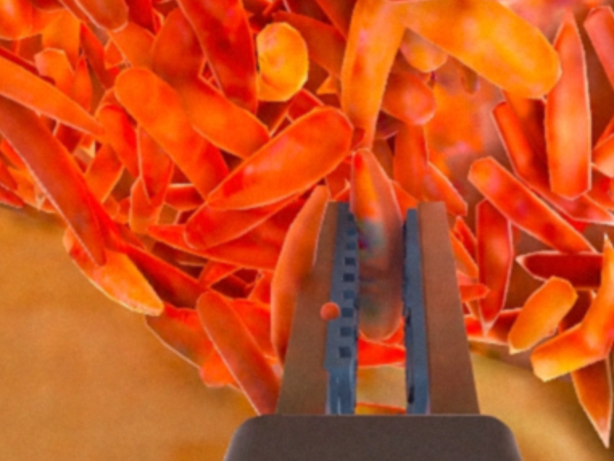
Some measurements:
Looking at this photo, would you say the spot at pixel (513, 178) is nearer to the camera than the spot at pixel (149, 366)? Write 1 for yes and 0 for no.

1

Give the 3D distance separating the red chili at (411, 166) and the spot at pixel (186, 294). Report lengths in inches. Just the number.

3.2

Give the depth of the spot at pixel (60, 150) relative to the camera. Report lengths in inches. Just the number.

6.5

